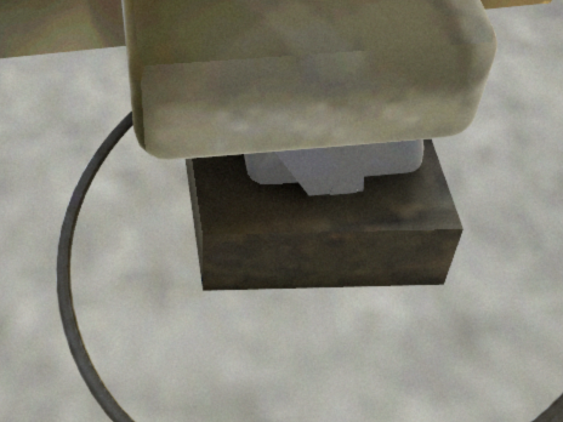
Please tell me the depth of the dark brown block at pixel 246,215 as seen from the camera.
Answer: 23.7 centimetres, roughly.
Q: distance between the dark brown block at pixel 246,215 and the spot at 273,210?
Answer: Best guess: 0.7 centimetres.
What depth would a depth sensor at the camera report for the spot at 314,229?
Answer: That's 23.5 centimetres.
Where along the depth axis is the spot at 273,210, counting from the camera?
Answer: It's roughly 23.9 centimetres from the lens.
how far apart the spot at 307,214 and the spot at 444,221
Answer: About 3.5 centimetres.
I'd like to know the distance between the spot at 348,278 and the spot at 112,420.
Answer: 7.4 centimetres
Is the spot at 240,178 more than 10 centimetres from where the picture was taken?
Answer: yes
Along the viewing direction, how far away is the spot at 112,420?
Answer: I'd say 22.1 centimetres.
